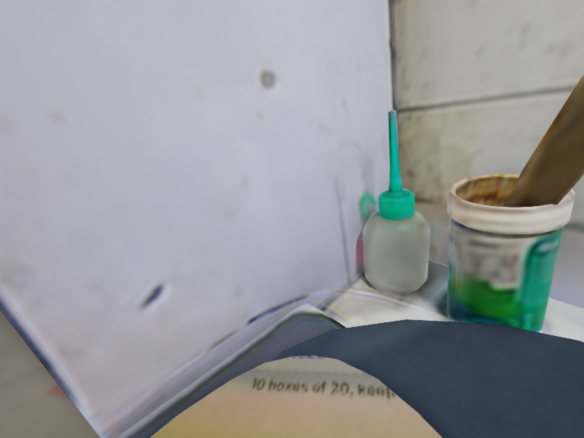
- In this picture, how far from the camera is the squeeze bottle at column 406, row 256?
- 184 millimetres
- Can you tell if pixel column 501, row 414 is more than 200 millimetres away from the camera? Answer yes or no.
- no
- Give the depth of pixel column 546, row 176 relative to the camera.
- 106 millimetres
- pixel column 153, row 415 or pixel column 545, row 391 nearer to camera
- pixel column 545, row 391
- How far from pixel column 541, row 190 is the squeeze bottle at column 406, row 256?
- 87 millimetres
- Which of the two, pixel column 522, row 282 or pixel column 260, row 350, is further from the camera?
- pixel column 260, row 350
